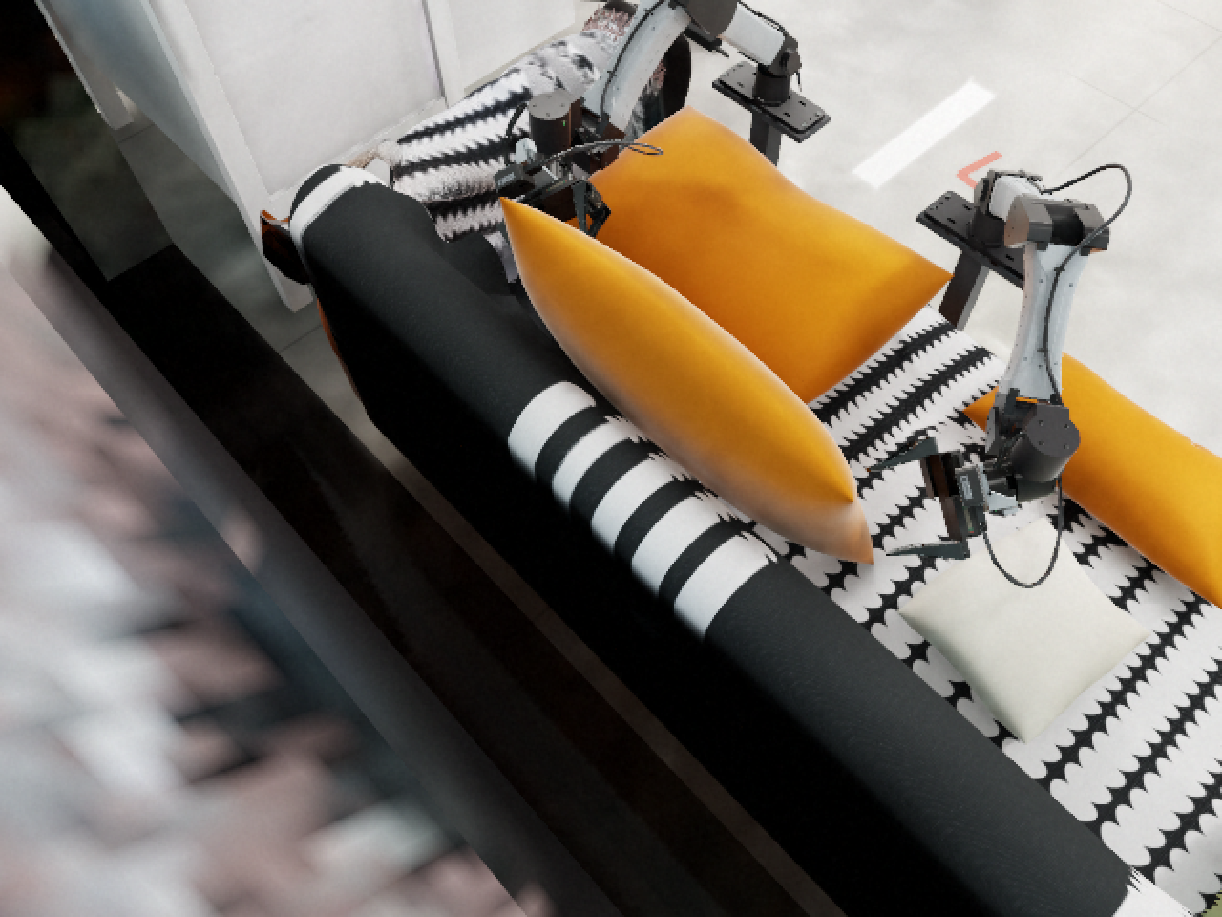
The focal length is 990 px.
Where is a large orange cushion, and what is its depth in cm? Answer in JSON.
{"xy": [663, 377], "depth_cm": 105.4}
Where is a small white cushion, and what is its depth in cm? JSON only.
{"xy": [1037, 639], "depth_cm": 115.8}
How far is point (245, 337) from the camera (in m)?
2.04
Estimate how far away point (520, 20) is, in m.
2.07
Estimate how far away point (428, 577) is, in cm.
175.0
